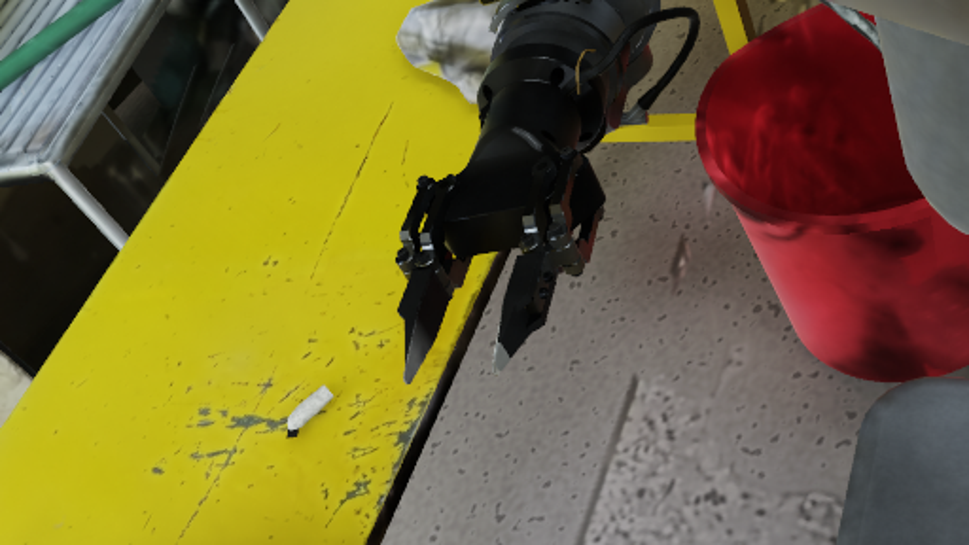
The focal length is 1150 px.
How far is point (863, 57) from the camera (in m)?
1.234
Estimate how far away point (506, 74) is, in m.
0.591
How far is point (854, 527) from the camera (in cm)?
87.0
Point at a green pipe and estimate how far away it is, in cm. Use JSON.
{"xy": [29, 50], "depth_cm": 141.7}
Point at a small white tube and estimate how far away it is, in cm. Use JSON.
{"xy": [313, 404], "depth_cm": 75.1}
